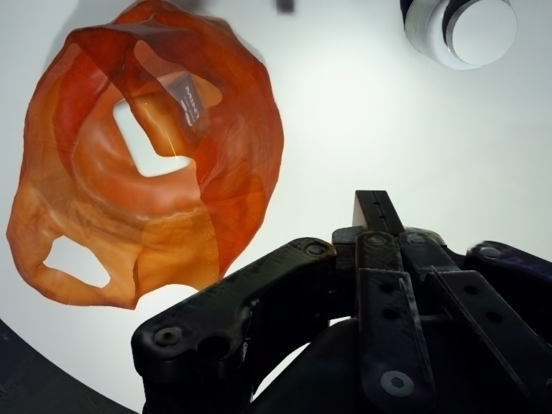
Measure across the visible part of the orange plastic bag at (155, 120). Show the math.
Actual span ≈ 26.4 cm
Endpoints: (125, 309), (175, 3)
Span in the image = √((175 - 125)² + (309 - 3)²) = 310 px
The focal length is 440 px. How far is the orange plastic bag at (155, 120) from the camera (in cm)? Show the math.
Distance = focal length · actual span / span in the image = 440 · 26.4 / 310 = 37.5 cm
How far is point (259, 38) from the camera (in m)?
0.367
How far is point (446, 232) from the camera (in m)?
0.445
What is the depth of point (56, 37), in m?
0.373
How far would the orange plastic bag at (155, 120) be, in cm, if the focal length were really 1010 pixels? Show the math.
Distance = focal length · actual span / span in the image = 1010 · 26.4 / 310 = 86.0 cm
